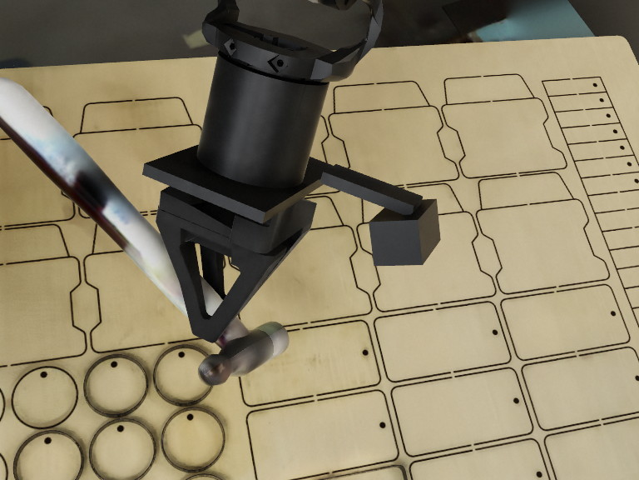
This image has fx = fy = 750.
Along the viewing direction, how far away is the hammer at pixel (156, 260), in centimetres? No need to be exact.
Its depth is about 42 centimeters.
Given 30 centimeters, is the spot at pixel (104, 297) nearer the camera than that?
No
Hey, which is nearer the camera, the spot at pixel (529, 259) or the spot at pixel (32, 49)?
Pretty sure it's the spot at pixel (529, 259).
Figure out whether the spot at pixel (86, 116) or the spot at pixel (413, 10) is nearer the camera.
Going with the spot at pixel (86, 116).
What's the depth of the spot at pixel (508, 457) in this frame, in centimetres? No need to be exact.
The depth is 55 centimeters.
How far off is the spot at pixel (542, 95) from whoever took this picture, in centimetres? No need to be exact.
About 70 centimeters from the camera.
